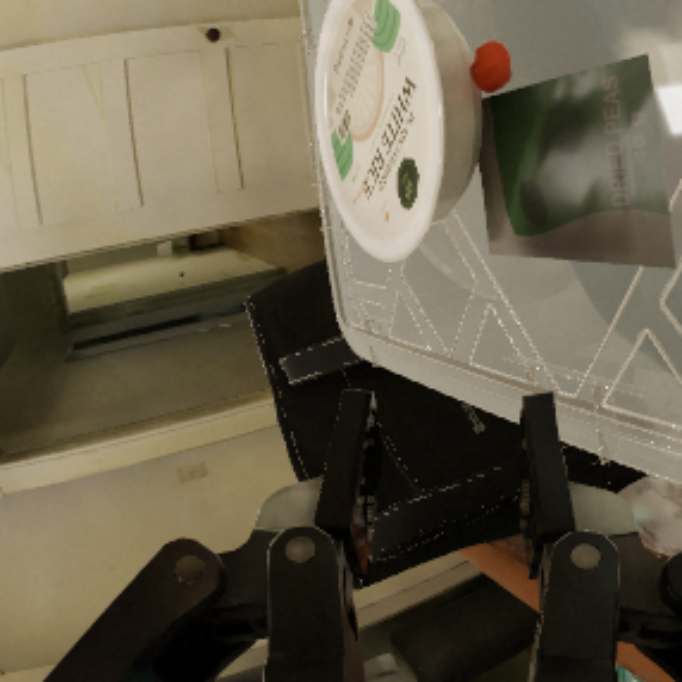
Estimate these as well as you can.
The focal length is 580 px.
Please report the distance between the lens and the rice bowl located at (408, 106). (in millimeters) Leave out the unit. 220
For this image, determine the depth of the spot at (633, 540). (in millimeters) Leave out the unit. 91
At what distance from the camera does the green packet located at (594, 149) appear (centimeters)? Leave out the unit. 16
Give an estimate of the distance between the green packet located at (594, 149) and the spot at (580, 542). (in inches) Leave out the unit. 5
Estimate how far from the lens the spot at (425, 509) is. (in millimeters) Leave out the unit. 447
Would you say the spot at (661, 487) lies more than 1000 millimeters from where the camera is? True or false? false
